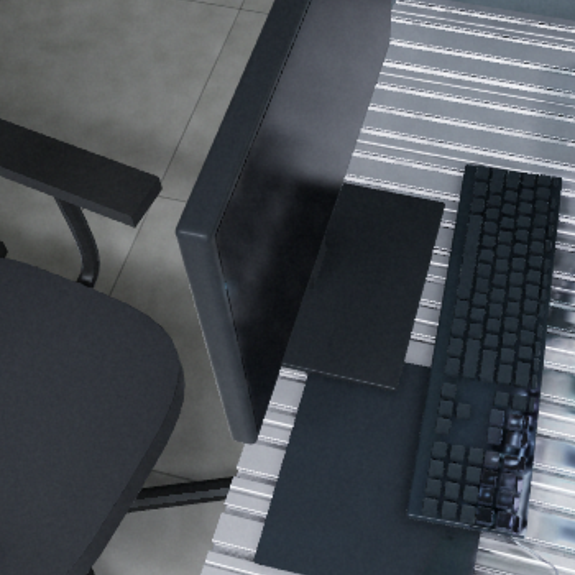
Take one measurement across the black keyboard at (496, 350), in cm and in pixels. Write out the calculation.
True size ≈ 11.6 cm
Endpoints: (435, 340), (543, 358)
Size in pixels = sqrt((543 - 435)^2 + (358 - 340)^2) = 109 px
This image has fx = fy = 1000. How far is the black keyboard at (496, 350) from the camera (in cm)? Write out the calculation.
Distance = focal length * true size / size in pixels = 1000 * 11.6 / 109 = 106.4 cm
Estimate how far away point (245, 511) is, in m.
1.010
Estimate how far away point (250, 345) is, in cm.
80.7
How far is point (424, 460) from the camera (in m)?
1.005
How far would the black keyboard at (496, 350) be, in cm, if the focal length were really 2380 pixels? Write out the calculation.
Distance = focal length * true size / size in pixels = 2380 * 11.6 / 109 = 253.3 cm
